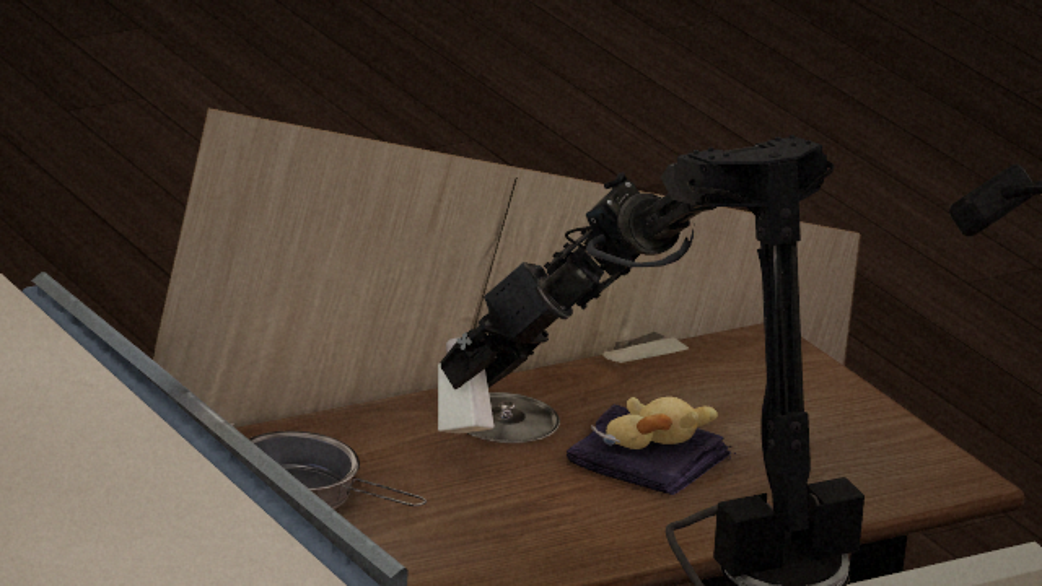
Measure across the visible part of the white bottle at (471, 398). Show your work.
Actual size ≈ 4.2 cm
Opposite edges: (438, 398), (490, 398)
Apparent size = 490 - 438 = 52 px
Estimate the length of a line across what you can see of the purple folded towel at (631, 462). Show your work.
Actual size ≈ 12.4 cm
Opposite edges: (576, 464), (722, 460)
Apparent size = √((722 - 576)² + (464 - 460)²) = 146 px
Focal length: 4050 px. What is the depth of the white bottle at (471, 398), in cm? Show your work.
Distance from the camera = focal length × actual size / apparent size = 4050 × 4.2 / 52 = 327.1 cm
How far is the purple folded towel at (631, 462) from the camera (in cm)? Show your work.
Distance from the camera = focal length × actual size / apparent size = 4050 × 12.4 / 146 = 344.0 cm
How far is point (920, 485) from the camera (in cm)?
333.7
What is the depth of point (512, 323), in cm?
320.1
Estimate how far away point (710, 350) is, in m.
3.539
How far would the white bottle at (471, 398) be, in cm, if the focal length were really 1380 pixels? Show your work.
Distance from the camera = focal length × actual size / apparent size = 1380 × 4.2 / 52 = 111.5 cm
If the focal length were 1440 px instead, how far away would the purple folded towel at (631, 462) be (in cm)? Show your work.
Distance from the camera = focal length × actual size / apparent size = 1440 × 12.4 / 146 = 122.3 cm
